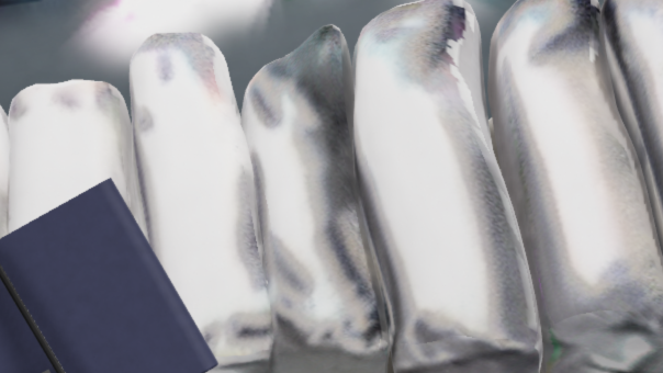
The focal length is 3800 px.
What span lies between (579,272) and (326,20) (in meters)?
0.352

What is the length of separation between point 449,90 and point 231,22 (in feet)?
0.910

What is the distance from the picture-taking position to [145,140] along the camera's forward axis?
183.5 centimetres

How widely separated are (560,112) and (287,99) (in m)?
0.133

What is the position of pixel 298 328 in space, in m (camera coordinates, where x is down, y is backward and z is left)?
(0.066, -1.762, 0.016)

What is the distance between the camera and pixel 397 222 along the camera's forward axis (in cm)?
178.5

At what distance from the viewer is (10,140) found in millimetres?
1850

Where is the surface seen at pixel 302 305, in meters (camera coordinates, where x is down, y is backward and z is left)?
(0.055, -1.769, 0.014)

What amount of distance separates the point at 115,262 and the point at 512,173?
42.2 cm

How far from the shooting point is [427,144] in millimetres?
1806

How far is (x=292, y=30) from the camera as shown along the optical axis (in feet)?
6.793

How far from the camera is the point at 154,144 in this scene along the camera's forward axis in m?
1.832

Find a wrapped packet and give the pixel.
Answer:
(441, 250)

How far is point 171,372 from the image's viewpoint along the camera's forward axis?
1.441 meters

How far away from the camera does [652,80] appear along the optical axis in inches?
72.27
